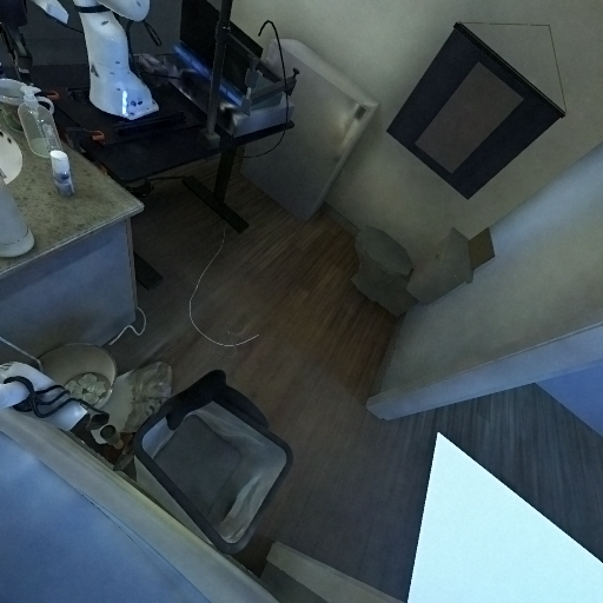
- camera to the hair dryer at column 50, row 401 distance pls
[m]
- 0.56m.
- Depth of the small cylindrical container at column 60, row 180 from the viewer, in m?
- 0.77m.
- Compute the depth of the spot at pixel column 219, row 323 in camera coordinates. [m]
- 1.69m.
